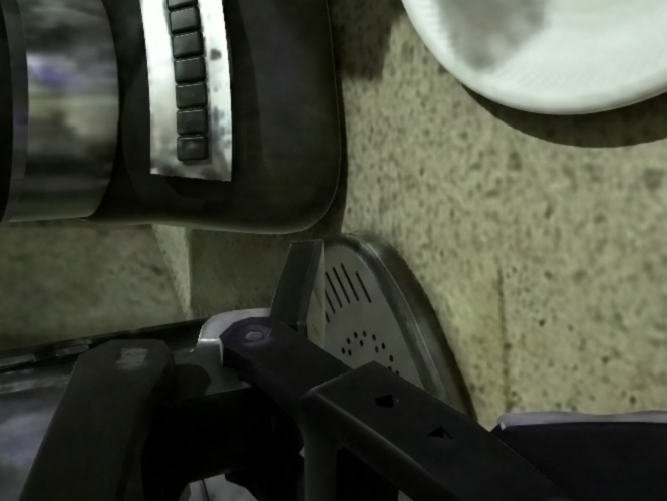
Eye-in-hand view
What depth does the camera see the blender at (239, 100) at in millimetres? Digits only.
379
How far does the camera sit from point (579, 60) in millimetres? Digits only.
259
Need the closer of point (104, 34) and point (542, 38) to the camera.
point (542, 38)
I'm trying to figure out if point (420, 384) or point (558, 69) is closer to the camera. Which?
point (558, 69)
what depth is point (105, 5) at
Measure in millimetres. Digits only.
405
